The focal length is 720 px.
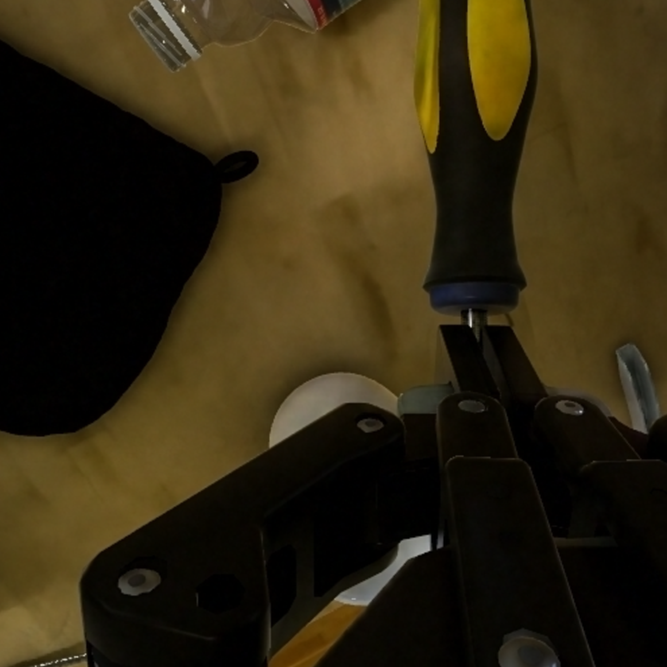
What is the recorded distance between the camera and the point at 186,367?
366mm

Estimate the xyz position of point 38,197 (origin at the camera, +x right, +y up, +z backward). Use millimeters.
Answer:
(-123, 56, -297)

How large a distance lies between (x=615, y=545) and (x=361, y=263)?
28.3 cm

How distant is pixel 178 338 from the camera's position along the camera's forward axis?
35.8 centimetres

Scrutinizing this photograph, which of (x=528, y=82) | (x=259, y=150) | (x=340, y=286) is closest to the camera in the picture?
(x=528, y=82)

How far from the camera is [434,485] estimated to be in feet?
0.395

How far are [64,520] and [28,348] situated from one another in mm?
110

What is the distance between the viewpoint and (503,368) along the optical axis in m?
0.144

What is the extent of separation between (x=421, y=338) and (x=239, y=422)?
0.111 m

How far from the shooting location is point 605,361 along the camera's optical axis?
1.509 ft

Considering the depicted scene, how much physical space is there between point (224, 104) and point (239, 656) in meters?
0.275

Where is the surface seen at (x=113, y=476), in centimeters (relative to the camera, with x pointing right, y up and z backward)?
(-11.6, -7.6, -38.0)

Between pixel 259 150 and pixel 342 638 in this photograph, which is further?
pixel 259 150

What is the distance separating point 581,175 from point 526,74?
9.67 inches

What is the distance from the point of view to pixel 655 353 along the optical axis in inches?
18.55

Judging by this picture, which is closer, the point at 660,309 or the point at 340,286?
the point at 340,286

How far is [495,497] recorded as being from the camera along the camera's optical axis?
3.69 inches

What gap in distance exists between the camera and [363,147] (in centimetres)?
34.5

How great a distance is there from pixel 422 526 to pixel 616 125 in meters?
0.328

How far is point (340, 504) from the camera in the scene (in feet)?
0.406

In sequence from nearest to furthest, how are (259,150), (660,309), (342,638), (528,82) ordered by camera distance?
(342,638) → (528,82) → (259,150) → (660,309)

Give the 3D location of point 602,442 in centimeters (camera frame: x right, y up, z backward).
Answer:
(4.2, -1.7, -11.5)
